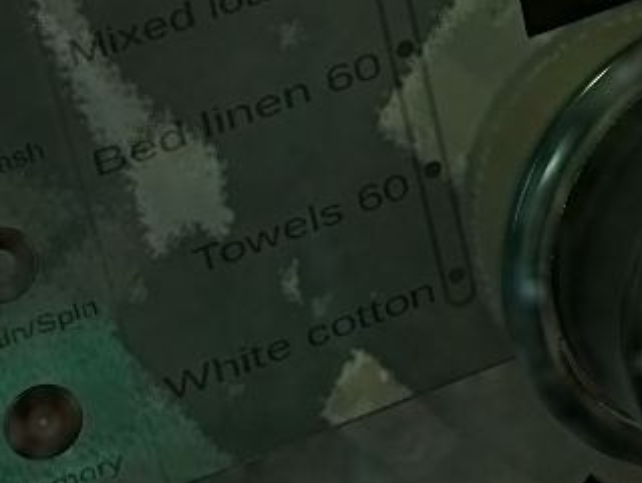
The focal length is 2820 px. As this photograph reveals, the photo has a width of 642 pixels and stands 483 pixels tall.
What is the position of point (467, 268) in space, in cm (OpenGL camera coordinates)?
(1.8, -0.3, -33.7)

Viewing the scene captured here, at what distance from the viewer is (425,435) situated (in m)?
0.342

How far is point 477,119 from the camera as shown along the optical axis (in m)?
0.331

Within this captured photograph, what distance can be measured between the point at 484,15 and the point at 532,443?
0.184ft

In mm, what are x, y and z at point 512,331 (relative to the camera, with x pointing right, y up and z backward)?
(23, -11, -340)

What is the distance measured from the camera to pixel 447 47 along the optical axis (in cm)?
32.7

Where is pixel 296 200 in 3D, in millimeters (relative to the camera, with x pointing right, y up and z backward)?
(-3, 5, -326)

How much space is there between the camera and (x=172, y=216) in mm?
320

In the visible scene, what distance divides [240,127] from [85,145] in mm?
18

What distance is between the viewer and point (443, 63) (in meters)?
0.327

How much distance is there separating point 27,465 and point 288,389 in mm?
32

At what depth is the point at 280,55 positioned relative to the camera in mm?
319

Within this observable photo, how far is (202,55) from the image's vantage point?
0.316 m

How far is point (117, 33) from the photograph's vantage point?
311 mm

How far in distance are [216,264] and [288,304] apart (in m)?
0.011

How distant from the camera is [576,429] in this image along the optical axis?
1.138ft

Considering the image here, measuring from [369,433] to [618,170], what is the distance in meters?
0.044
